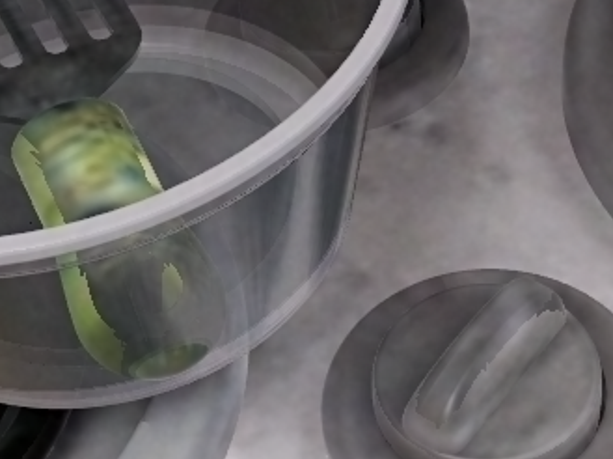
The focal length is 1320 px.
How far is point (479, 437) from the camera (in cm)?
19.9
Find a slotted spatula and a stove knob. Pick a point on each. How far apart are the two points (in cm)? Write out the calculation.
Slotted spatula: at (73, 140), depth ≈ 19.4 cm
Stove knob: at (518, 377), depth ≈ 20.4 cm
Offset across the image ≈ 7.5 cm
Depth offset = 20.4 - 19.4 = 1.0 cm
Straight-line distance = √(offset across the image² + depth offset²) = √(7.5² + 1.0²) = 7.6 cm
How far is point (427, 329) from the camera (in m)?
0.211
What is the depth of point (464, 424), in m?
0.196
